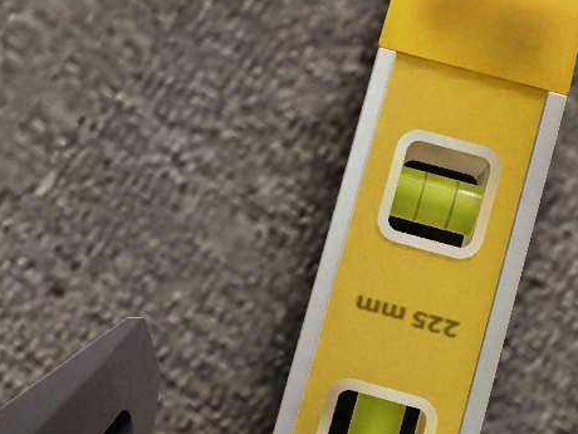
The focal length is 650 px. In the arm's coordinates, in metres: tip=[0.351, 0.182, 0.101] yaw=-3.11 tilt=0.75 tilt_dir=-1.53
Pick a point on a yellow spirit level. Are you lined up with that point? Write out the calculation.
Yellow spirit level: pixel (386, 297)
Spot straight below the gripper: (392, 342)
Gap right in the image: about -0.001 m
Gap up in the image: about 0.008 m
Image right, in the arm's axes = (cos(yaw), sin(yaw)) = (cos(-3.11), sin(-3.11)) = (-1.000, -0.032)
Image up, in the arm's axes = (-sin(yaw), cos(yaw)) = (0.032, -1.000)
Move = gap right * image right + gap up * image up = -0.001 * (-1.000, -0.032) + 0.008 * (0.032, -1.000) = (0.001, -0.008) m
New position = tip + move = (0.351, 0.182) + (0.001, -0.008) = (0.352, 0.174) m
Distance to move = sqrt(0.001^2 + (-0.008)^2) = 0.008 m
Lined up (within 0.02 m)? 0.008 < 0.02, so yes
